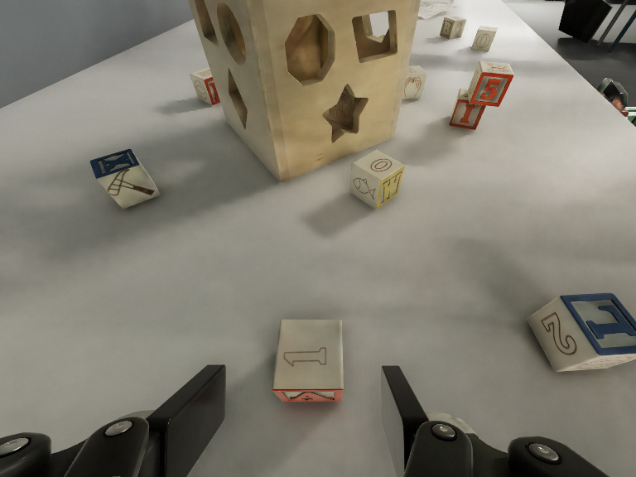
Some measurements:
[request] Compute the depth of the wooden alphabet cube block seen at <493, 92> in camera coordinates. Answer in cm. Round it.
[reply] 25
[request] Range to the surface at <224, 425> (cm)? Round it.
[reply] 13
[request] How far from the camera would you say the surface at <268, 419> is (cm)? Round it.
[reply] 13
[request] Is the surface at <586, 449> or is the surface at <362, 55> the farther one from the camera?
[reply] surface at <362, 55>
